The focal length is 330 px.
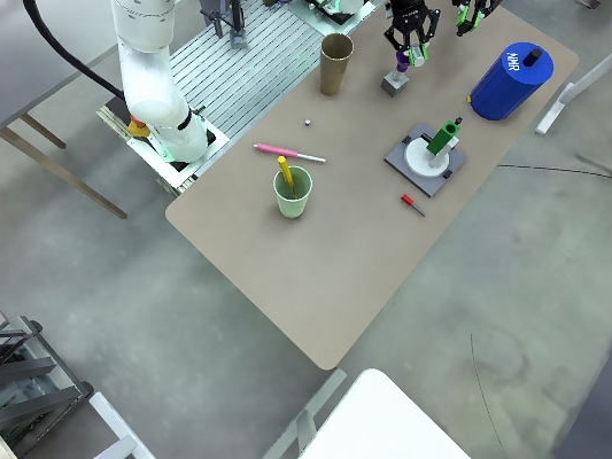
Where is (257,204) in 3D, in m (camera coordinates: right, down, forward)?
(-0.137, -0.069, 0.926)

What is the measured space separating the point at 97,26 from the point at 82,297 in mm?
1273

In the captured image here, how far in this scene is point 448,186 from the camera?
0.976 meters

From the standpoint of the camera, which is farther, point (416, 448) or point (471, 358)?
point (471, 358)

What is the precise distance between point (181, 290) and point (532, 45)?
168.3 centimetres

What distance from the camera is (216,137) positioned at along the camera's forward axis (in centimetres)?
114.4

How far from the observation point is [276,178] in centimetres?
78.1

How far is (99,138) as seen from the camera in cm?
191.5

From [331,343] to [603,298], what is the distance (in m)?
1.793

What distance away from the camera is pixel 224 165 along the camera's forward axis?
952 mm

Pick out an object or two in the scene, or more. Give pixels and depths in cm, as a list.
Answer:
- pink-handled rod (283, 153): 95.6 cm
- brown cup (333, 53): 96.2 cm
- lab instrument (426, 150): 97.5 cm
- blue cylinder (501, 90): 93.8 cm
- block (400, 86): 101.1 cm

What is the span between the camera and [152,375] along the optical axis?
1593 mm

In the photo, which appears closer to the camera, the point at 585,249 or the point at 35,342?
the point at 35,342

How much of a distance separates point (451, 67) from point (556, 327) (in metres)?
1.474

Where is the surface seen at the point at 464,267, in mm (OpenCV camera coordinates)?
(840, 205, 1838)

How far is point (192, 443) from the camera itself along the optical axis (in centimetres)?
152.8

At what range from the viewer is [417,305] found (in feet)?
5.798

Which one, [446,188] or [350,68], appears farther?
[350,68]
